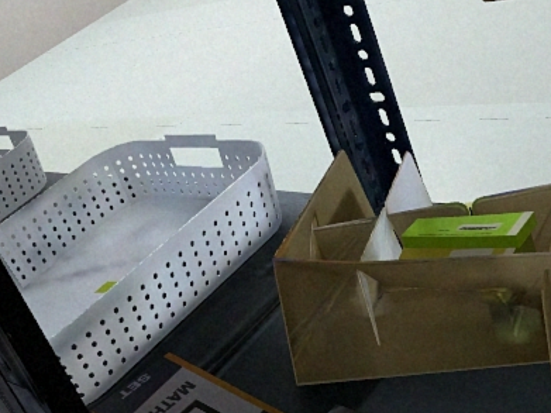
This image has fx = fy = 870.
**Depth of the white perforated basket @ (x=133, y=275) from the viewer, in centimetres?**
68.4cm.

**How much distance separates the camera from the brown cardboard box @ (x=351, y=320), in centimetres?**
57.7cm.

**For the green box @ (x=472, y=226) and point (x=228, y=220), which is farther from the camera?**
Point (x=228, y=220).

